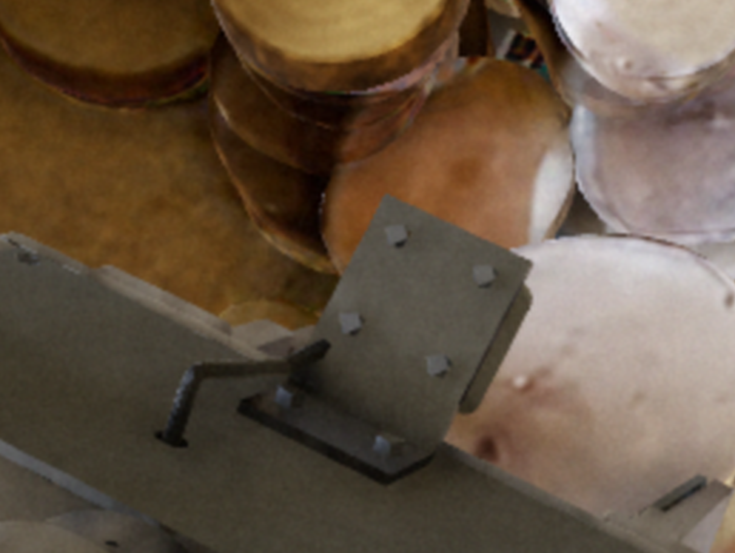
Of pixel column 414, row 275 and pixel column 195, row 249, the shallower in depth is pixel column 414, row 275.
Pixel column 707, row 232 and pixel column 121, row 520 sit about 0.329 m from each other.
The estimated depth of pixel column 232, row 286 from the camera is 0.779 m.
